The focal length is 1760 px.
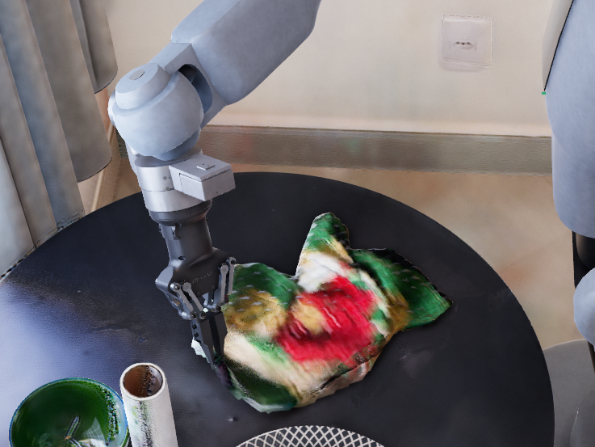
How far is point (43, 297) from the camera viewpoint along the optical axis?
83.89 inches

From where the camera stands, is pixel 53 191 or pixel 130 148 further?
pixel 53 191

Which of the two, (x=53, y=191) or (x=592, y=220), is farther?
(x=53, y=191)

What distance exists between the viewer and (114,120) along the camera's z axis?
1.890m

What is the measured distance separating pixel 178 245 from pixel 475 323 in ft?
1.255

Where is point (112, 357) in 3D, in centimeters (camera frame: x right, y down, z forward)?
(-21.8, 15.8, 207.2)

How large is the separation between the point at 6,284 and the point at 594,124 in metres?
0.783

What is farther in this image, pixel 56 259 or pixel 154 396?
pixel 56 259

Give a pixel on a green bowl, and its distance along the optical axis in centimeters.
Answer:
(56,445), 199.0 centimeters

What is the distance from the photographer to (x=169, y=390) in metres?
2.039

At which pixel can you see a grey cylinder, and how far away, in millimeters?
[141, 405], 1796 millimeters

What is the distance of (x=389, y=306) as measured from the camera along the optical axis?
6.852ft

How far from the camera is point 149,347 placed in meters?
2.077

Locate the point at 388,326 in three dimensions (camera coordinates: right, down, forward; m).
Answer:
(0.107, 0.122, 2.071)

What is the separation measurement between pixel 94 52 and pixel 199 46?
69.7 cm

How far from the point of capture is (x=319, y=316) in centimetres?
208.3

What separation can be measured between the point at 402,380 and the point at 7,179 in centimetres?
52.5

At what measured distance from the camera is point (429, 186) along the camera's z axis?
10.478 ft

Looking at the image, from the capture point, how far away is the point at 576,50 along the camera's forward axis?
1.719 meters
